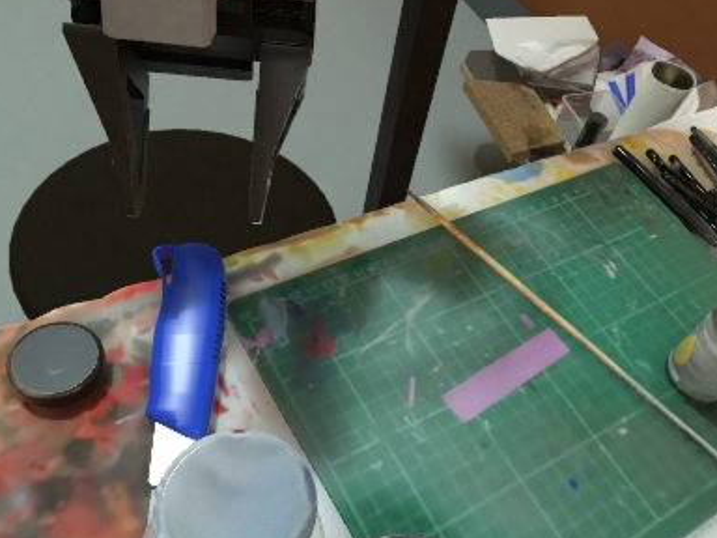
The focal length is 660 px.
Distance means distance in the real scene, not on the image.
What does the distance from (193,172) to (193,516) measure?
72.9cm

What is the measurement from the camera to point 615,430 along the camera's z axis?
0.339 m

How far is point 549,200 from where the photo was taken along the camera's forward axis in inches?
17.30

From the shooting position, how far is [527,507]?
30.8cm

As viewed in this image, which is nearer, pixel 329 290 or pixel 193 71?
pixel 193 71

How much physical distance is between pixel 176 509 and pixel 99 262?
0.639 meters

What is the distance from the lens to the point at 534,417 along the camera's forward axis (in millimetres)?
338

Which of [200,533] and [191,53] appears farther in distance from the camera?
[191,53]

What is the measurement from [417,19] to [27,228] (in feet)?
1.592

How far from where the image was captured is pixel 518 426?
334mm

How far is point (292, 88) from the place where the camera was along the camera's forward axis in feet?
0.956

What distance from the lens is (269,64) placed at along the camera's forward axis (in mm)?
287

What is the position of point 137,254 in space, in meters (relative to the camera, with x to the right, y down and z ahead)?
(-0.244, -0.014, 0.753)

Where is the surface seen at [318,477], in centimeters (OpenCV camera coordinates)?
(-1.8, 9.8, 30.7)

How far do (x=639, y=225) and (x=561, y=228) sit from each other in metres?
0.058

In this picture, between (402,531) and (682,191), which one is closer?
(402,531)

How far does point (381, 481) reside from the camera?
1.011 ft
